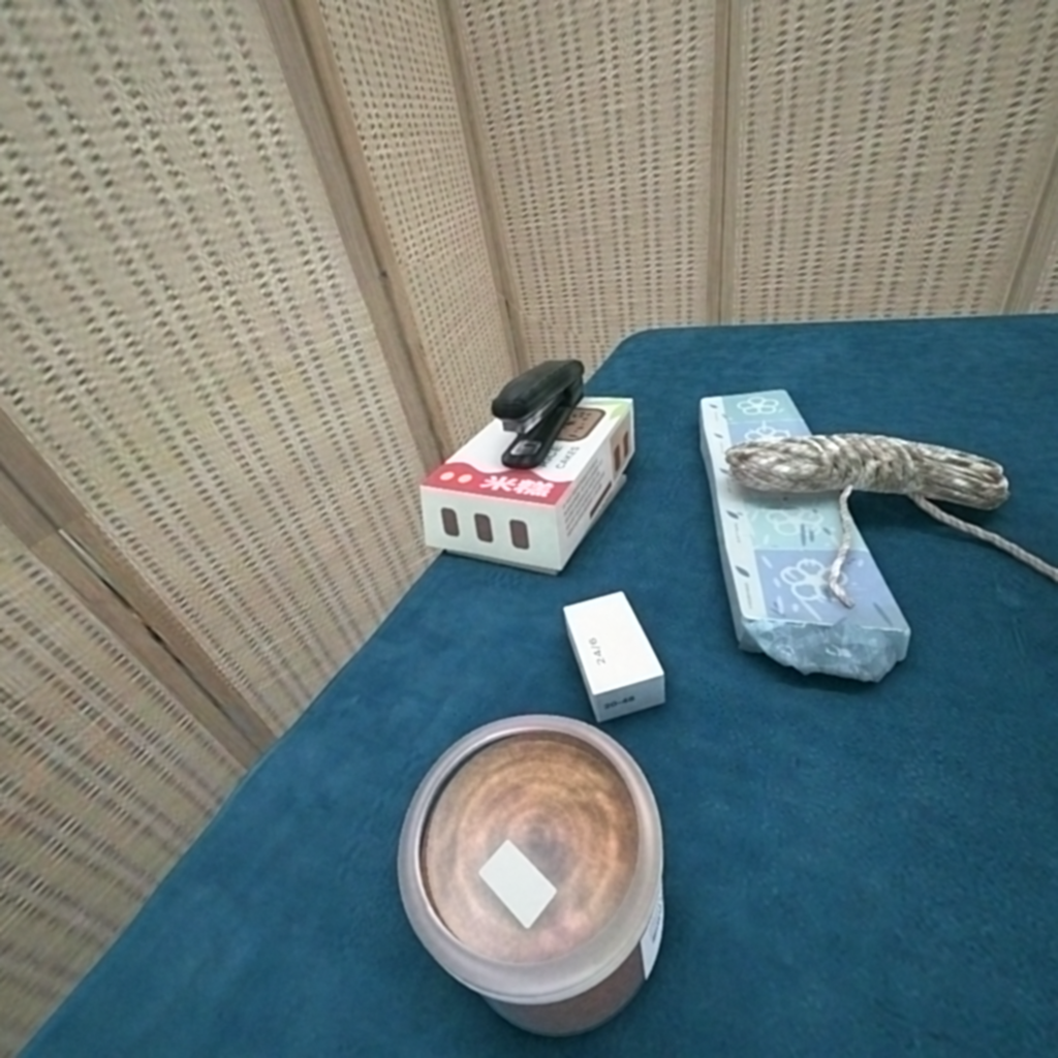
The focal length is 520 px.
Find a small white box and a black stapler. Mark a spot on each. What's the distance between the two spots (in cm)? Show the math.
Small white box: pixel (628, 664), depth ≈ 26.8 cm
Black stapler: pixel (538, 413), depth ≈ 38.6 cm
Gap across the image ≈ 16.2 cm
Depth gap = 38.6 − 26.8 = 11.8 cm
Total distance = √(gap across the image² + depth gap²) = √(16.2² + 11.8²) = 20.0 cm
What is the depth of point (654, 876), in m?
0.158
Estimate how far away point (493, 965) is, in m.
0.147
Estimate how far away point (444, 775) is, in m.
0.195
